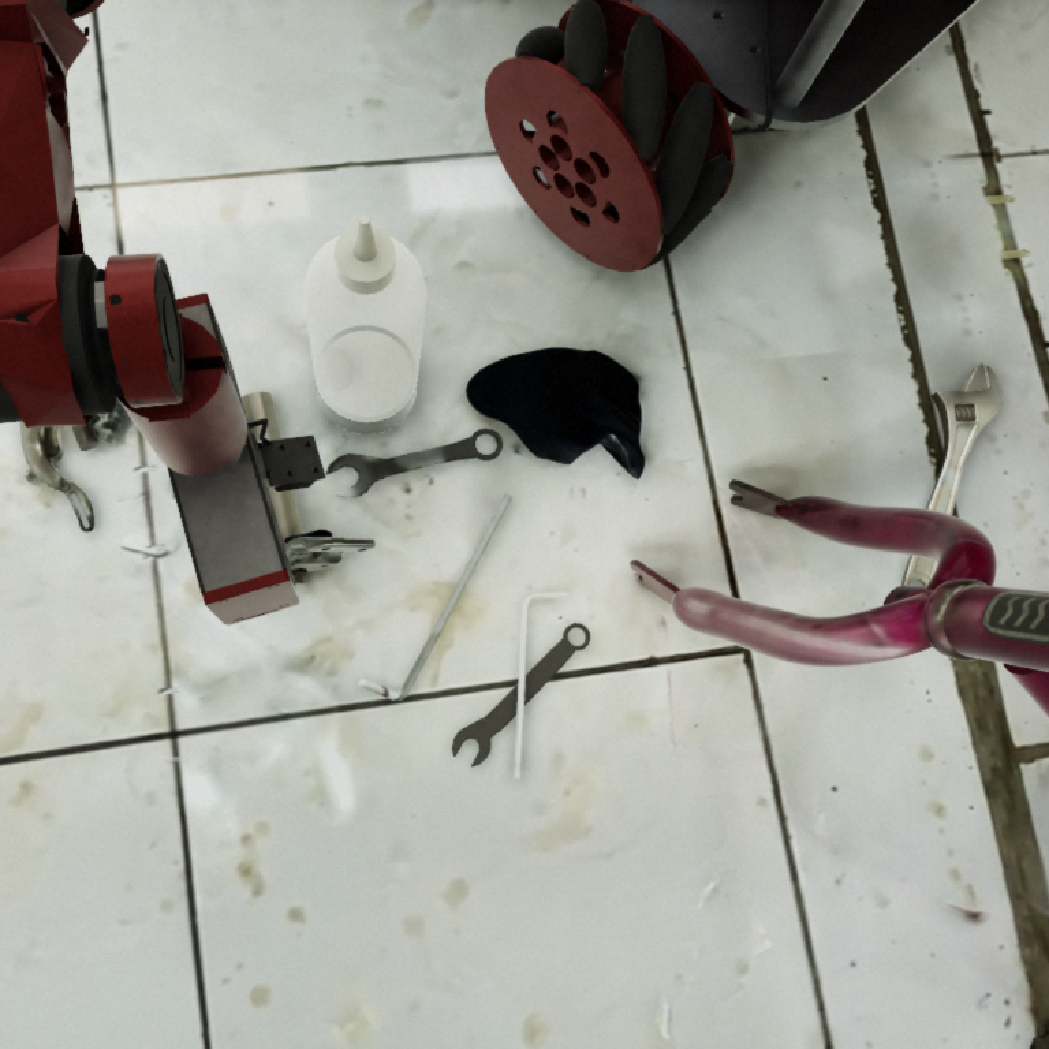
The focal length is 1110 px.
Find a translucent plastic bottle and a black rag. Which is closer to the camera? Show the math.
Translucent plastic bottle: at (348, 376), depth ≈ 69.4 cm
Black rag: at (533, 392), depth ≈ 80.9 cm
Comparison: 69.4 < 80.9
Answer: translucent plastic bottle
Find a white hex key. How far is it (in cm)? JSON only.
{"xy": [525, 656], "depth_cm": 78.0}
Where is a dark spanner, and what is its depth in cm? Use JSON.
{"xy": [497, 715], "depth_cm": 77.1}
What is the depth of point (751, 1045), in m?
0.747
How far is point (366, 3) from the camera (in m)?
0.892
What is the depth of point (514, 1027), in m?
0.732
